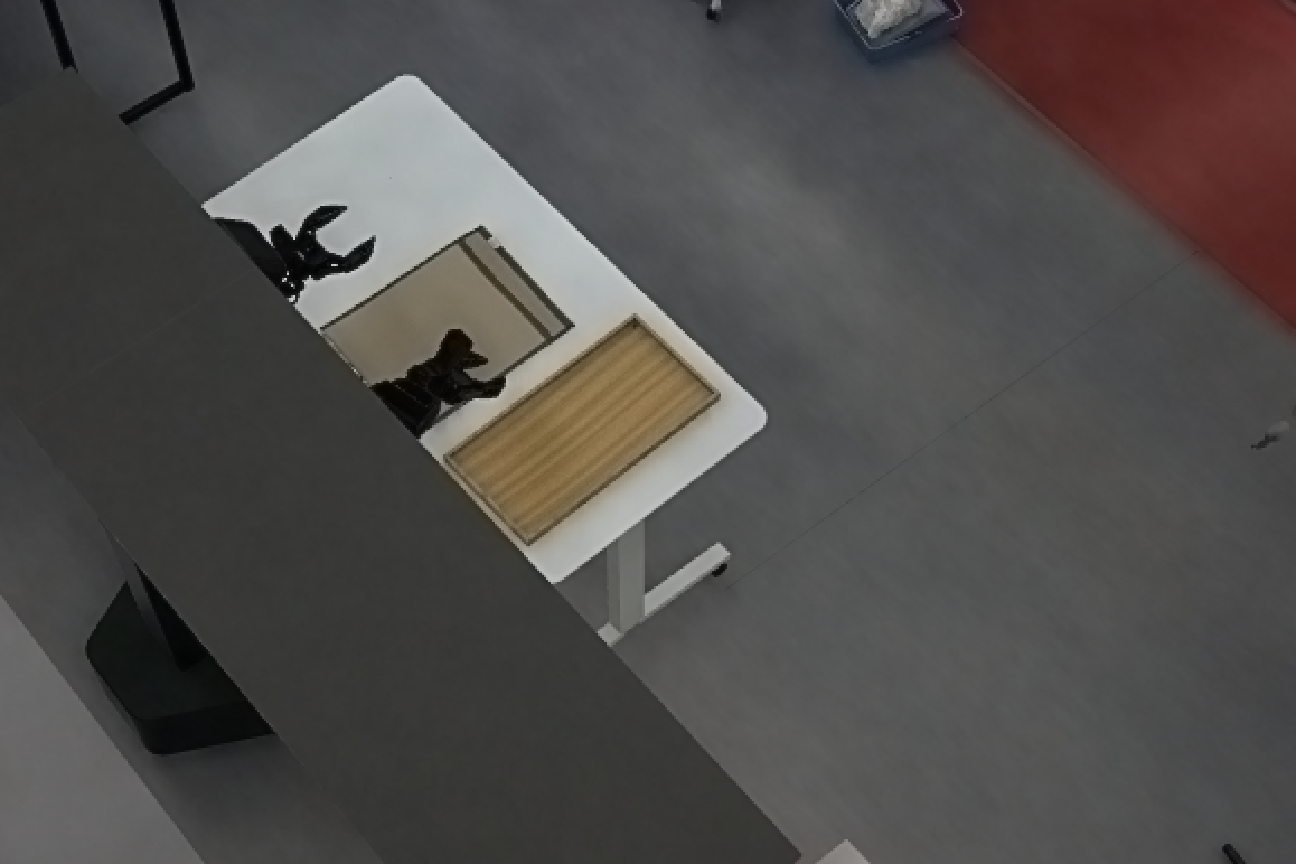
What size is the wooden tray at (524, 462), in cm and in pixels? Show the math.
True span ≈ 48.2 cm
Opposite edges: (490, 497), (671, 358)
Span in the image = √((671 − 490)² + (497 − 358)²) = 228 px
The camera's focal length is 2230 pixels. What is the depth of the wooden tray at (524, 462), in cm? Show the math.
Distance from the camera = focal length × true span / span in the image = 2230 × 48.2 / 228 = 471.4 cm
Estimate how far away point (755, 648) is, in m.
5.121
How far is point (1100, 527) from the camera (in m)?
5.261
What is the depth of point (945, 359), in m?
5.503
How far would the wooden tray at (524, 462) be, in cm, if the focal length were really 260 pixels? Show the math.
Distance from the camera = focal length × true span / span in the image = 260 × 48.2 / 228 = 55.0 cm
